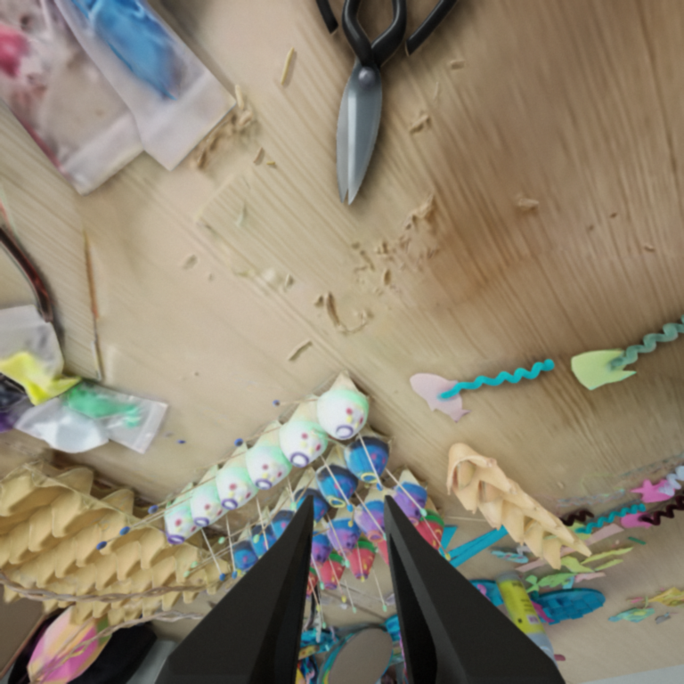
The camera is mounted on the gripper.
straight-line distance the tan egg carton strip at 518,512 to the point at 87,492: 47.4 centimeters
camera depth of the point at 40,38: 11.0 centimeters
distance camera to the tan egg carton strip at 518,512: 28.8 centimeters
